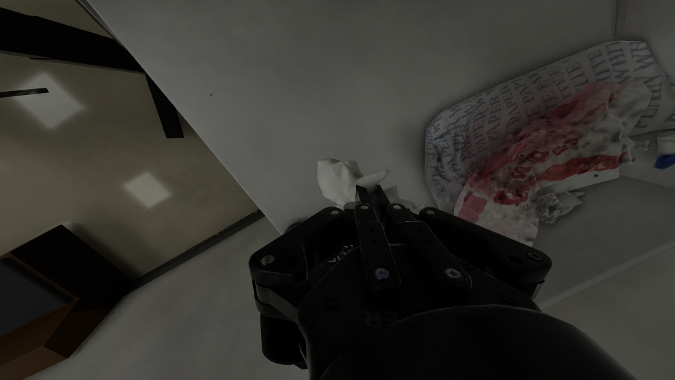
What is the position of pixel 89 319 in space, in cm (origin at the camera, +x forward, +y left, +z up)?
(105.5, 121.0, -63.3)

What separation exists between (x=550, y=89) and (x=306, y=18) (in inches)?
14.06

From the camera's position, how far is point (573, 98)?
28.2cm

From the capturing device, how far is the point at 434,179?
360mm

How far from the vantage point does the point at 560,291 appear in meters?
0.323

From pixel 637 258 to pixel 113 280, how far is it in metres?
1.964

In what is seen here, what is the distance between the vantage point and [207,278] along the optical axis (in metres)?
0.935

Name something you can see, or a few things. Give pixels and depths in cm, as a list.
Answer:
- crumpled white tissue [332,179]: 18.7 cm

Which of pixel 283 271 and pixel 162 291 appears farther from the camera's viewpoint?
pixel 162 291

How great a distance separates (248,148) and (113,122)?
1.184 metres

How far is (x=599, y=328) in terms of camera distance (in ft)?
0.939

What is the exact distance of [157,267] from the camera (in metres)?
1.350

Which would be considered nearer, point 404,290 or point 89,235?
point 404,290

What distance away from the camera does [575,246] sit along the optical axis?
0.360 meters

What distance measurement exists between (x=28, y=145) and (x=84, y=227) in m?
0.457

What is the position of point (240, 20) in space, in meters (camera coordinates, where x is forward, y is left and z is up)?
(0.260, 0.116, 0.204)

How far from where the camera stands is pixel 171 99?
28.2 centimetres
